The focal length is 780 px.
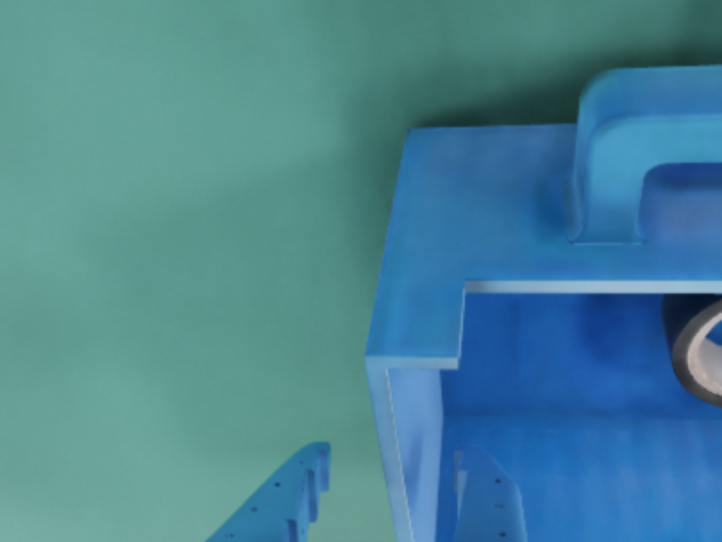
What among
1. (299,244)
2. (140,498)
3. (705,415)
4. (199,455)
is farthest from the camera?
(140,498)

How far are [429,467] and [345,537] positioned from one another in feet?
0.459

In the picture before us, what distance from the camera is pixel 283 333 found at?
260 millimetres

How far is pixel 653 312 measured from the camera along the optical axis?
22.8cm

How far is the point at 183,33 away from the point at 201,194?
49 millimetres

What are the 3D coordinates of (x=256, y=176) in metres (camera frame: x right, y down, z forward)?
(-0.029, -0.026, 0.217)

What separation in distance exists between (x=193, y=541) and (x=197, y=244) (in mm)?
187

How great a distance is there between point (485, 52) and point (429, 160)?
0.028 m

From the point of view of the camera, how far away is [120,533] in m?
0.368

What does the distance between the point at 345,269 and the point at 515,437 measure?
8.4 centimetres

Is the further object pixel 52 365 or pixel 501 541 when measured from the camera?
pixel 52 365

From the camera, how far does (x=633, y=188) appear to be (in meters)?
0.150

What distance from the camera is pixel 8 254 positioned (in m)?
0.250

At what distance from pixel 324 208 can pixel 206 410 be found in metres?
0.111

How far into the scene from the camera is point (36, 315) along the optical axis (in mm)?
268

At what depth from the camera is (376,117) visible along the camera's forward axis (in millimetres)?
199

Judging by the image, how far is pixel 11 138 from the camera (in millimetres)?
218

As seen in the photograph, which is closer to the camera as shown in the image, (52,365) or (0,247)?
(0,247)

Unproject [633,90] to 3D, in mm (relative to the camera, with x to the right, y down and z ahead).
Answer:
(52, -34, 147)

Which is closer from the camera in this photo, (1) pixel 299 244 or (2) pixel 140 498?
(1) pixel 299 244

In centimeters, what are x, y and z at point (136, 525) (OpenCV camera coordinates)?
(-10.1, 11.5, 36.1)

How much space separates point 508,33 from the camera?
0.180 metres

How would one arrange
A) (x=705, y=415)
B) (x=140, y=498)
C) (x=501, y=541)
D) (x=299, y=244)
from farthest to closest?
(x=140, y=498) > (x=705, y=415) > (x=299, y=244) > (x=501, y=541)
